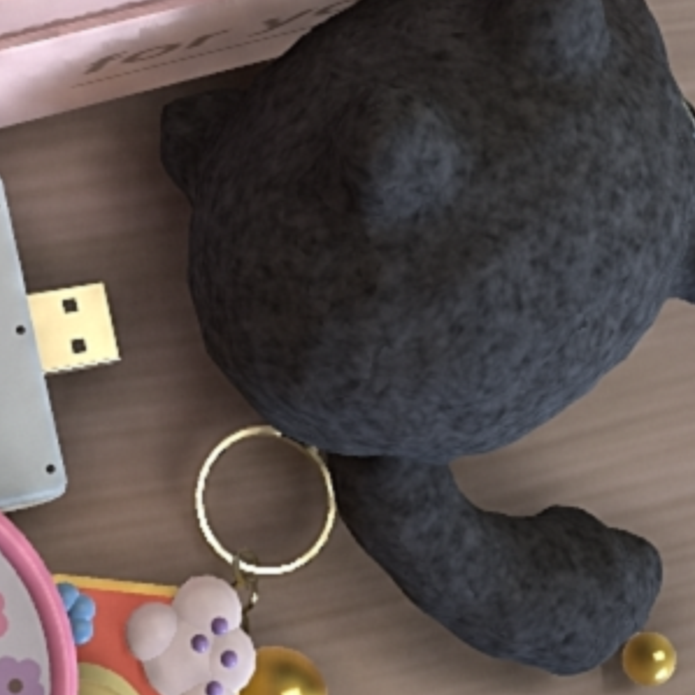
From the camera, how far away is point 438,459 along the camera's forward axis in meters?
0.333

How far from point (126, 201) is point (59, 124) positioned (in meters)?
0.015

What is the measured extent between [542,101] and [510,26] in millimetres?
11

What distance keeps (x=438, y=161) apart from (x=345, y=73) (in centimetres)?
2.2

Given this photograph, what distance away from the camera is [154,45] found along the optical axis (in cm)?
32.8

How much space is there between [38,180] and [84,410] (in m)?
0.035

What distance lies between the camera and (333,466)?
33.8 cm

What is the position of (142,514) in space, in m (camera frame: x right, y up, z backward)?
(-0.030, -0.025, -0.351)

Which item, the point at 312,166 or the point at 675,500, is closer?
the point at 312,166

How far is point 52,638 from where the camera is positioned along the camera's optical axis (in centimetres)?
30.1

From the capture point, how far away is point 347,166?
30.5 centimetres

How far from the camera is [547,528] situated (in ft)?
1.155

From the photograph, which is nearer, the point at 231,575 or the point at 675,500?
the point at 231,575

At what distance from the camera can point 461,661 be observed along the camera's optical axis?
36.6cm

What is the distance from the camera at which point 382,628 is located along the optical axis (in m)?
0.362

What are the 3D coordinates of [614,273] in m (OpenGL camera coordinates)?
(0.036, 0.010, -0.319)

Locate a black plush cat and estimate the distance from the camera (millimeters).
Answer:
[433, 280], 309 millimeters
